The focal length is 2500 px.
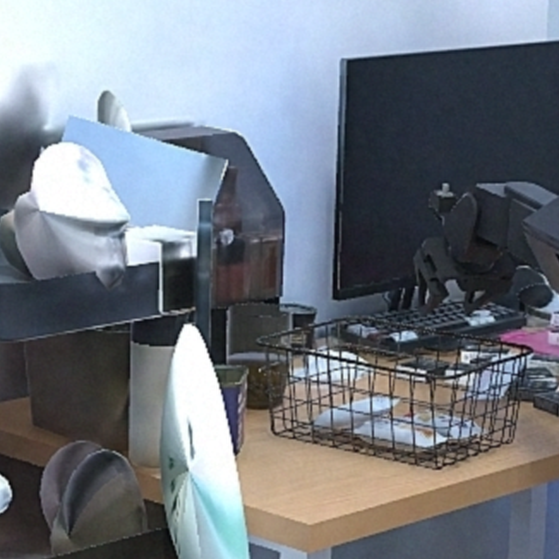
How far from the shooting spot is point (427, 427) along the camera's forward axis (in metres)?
3.044

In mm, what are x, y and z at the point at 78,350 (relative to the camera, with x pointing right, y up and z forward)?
(-238, -84, 2963)

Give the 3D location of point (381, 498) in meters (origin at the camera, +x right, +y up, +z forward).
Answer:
(0.114, -0.245, 2.815)

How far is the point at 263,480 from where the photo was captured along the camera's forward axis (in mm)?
2868

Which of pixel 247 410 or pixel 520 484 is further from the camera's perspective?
pixel 247 410

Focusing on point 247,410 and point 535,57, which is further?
point 535,57

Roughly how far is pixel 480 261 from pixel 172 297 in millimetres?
440

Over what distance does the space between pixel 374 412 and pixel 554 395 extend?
0.328m

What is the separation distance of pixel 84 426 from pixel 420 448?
40.0cm

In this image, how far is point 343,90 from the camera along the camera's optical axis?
3335 millimetres

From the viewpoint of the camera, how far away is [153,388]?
2.880 meters

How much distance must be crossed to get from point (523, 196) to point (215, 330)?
0.546 metres

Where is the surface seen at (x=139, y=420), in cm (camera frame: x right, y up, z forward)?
(-16.1, -16.3, 289.4)

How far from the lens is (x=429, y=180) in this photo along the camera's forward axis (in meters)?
3.492

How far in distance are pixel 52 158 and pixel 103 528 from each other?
1.362ft

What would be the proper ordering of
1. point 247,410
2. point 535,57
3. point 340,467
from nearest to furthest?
point 340,467
point 247,410
point 535,57

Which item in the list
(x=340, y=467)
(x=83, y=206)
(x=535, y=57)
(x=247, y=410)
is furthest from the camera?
(x=535, y=57)

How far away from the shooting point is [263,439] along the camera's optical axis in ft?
10.000

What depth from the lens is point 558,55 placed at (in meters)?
3.664

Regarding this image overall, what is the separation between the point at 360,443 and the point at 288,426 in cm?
11.3

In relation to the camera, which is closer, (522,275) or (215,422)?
(215,422)

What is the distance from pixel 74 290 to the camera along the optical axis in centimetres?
260.4

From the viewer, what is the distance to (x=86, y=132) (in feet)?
9.985
